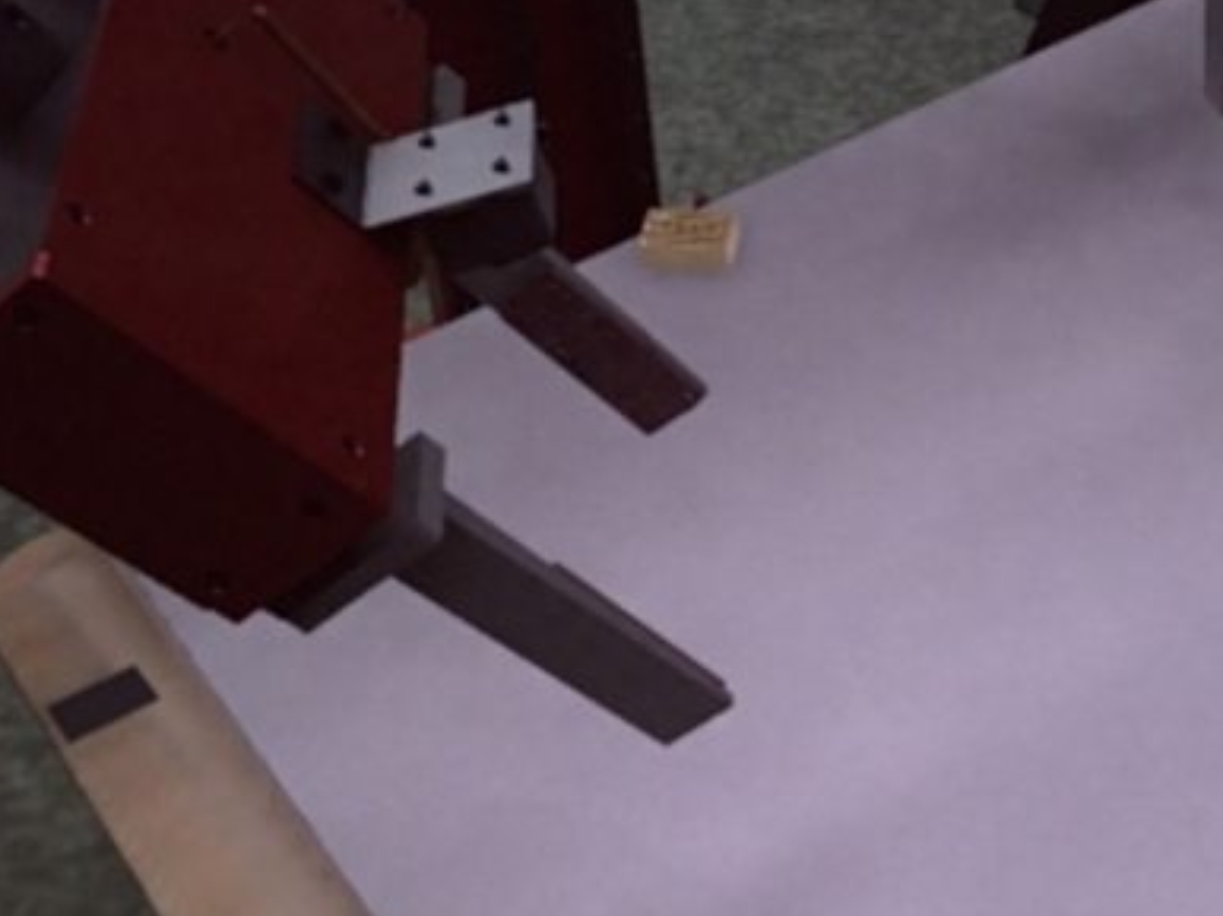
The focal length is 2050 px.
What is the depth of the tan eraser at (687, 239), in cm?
76.1
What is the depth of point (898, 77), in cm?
203.0
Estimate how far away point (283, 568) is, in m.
0.365
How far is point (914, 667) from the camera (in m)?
0.612
